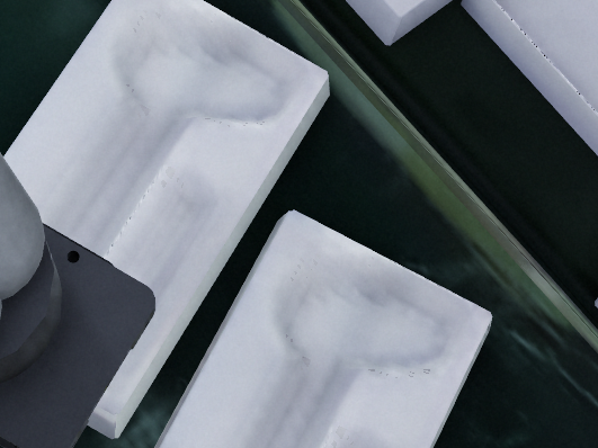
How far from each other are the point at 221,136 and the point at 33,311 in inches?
9.49

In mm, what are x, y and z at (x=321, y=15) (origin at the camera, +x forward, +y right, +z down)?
(875, 10, -90)

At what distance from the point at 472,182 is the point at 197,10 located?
137 millimetres

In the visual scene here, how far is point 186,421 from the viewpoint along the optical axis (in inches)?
31.12

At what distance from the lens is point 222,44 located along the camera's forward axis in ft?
2.848

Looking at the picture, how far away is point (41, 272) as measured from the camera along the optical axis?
24.10 inches

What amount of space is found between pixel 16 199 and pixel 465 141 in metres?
0.315

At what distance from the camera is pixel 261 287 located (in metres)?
0.816

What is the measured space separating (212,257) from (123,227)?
0.038 metres

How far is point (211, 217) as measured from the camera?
0.825 metres

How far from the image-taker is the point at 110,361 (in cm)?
65.3

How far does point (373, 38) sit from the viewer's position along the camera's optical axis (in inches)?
34.43

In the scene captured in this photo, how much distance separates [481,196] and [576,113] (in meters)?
0.055

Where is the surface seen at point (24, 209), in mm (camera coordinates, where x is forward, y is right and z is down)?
(593, -80, -4)

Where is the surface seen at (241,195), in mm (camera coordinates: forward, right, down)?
(829, -23, -12)

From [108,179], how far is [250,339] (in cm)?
9.5

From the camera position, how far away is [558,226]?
0.856m

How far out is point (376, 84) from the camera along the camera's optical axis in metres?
0.872

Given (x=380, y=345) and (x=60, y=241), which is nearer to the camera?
(x=60, y=241)
